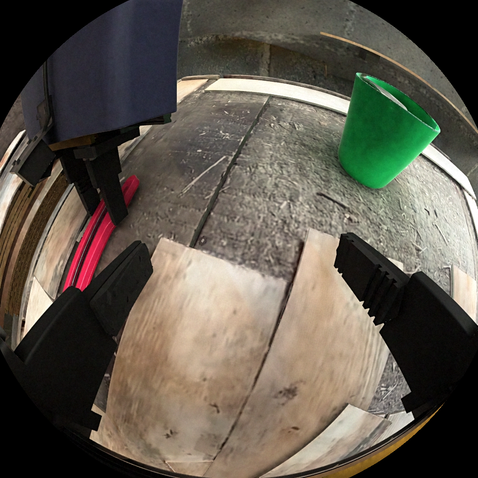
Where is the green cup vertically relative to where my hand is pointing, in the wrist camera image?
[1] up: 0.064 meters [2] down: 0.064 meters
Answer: 1
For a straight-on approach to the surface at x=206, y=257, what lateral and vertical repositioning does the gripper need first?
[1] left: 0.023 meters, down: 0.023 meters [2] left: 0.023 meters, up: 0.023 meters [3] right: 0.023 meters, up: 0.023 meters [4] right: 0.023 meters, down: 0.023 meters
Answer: 1
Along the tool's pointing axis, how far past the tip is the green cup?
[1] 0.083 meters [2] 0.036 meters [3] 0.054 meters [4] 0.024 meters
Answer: 3
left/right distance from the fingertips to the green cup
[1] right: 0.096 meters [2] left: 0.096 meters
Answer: 1
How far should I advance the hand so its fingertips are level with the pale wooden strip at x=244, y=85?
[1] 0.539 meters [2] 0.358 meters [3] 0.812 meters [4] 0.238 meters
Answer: 4
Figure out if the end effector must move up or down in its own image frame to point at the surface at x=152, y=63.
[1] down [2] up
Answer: 2
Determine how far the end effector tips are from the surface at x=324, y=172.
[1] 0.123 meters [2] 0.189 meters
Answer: 1
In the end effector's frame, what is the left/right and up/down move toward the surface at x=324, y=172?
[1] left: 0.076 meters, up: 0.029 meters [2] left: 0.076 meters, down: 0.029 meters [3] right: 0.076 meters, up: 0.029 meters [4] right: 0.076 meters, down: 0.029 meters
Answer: 3
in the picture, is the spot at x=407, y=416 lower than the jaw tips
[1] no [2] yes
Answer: 2
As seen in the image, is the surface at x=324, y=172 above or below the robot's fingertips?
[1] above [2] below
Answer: 1
